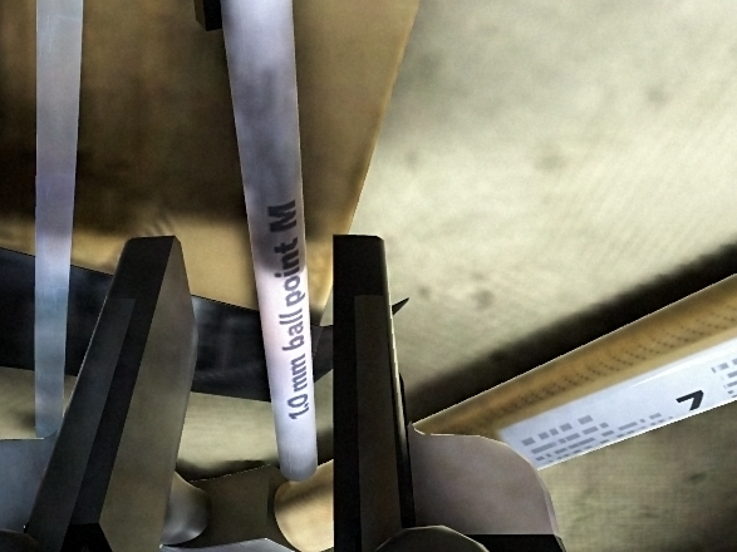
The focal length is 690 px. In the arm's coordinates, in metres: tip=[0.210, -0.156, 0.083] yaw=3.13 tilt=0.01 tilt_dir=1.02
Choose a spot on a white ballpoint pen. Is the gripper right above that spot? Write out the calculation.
White ballpoint pen: pixel (268, 49)
Spot straight below the gripper: (271, 240)
Error right in the picture ≈ 0.002 m
Error up in the picture ≈ 0.029 m
Picture right, in the arm's axes = (cos(yaw), sin(yaw)) = (cos(3.13), sin(3.13)) = (-1.000, 0.012)
Picture up, in the arm's axes = (-sin(yaw), cos(yaw)) = (-0.012, -1.000)
Move = error right × picture right + error up × picture up = 0.002 × (-1.000, 0.012) + 0.029 × (-0.012, -1.000) = (-0.002, -0.029) m
Target = tip + move = (0.210, -0.156) + (-0.002, -0.029) = (0.208, -0.185) m
Distance to move = √((-0.002)² + (-0.029)²) = 0.029 m
Lined up (within 0.02 m)? 0.029 ≥ 0.02, so no
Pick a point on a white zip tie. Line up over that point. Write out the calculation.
White zip tie: pixel (53, 73)
Spot straight below the gripper: (271, 240)
Error right in the picture ≈ -0.027 m
Error up in the picture ≈ 0.023 m
Picture right, in the arm's axes = (cos(yaw), sin(yaw)) = (cos(3.13), sin(3.13)) = (-1.000, 0.012)
Picture up, in the arm's axes = (-sin(yaw), cos(yaw)) = (-0.012, -1.000)
Move = error right × picture right + error up × picture up = -0.027 × (-1.000, 0.012) + 0.023 × (-0.012, -1.000) = (0.027, -0.023) m
Target = tip + move = (0.210, -0.156) + (0.027, -0.023) = (0.237, -0.179) m
Distance to move = √(0.027² + (-0.023)²) = 0.035 m
Lined up to begin with (within 0.02 m)? 0.035 ≥ 0.02, so no
